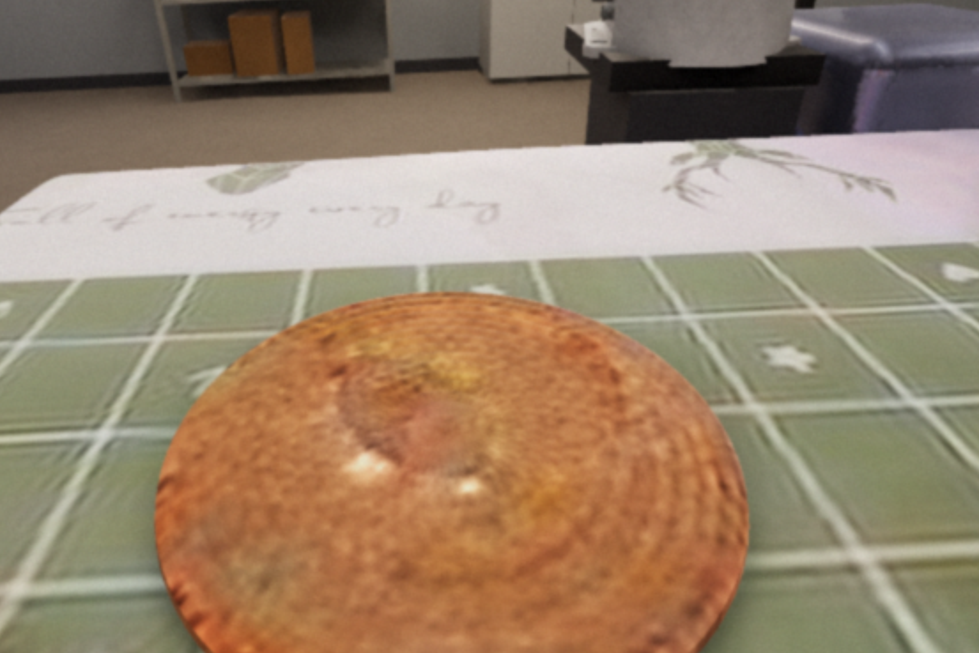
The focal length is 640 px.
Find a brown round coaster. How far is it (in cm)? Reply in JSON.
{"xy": [570, 574], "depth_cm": 13.9}
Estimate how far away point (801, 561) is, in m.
0.146
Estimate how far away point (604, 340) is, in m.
0.214
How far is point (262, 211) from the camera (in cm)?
33.4
